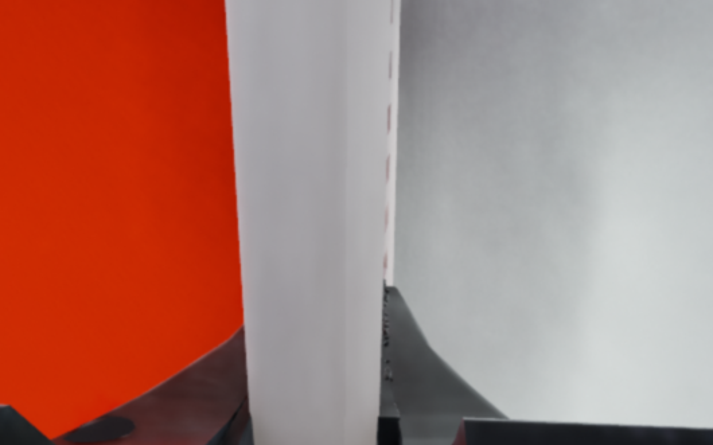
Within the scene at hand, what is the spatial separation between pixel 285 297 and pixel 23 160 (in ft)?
0.358

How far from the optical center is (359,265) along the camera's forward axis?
74 mm

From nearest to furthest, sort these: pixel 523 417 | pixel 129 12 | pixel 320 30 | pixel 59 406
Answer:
pixel 320 30 → pixel 129 12 → pixel 59 406 → pixel 523 417

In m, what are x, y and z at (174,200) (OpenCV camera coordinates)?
(-0.034, -0.004, 0.159)

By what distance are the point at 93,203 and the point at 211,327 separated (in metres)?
0.033

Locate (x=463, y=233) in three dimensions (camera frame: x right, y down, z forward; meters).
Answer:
(0.024, 0.002, 0.190)

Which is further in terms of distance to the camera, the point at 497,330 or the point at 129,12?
the point at 497,330

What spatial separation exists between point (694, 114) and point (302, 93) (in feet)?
0.379

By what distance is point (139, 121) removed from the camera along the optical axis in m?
0.157

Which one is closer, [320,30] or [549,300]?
[320,30]

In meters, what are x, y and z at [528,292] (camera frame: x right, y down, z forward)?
(0.039, 0.016, 0.189)

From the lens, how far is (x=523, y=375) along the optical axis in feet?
0.653

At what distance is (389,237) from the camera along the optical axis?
178 millimetres

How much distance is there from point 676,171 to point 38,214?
4.94 inches

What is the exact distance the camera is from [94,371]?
17.5 cm

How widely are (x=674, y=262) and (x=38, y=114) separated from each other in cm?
12.9

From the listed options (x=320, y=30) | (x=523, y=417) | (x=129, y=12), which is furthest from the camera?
(x=523, y=417)

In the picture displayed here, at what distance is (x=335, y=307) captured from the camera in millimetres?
75

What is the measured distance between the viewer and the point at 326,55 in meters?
0.065

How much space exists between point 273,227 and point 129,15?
9.9cm

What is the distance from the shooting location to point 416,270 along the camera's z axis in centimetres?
19.9

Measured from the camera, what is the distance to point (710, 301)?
0.173m
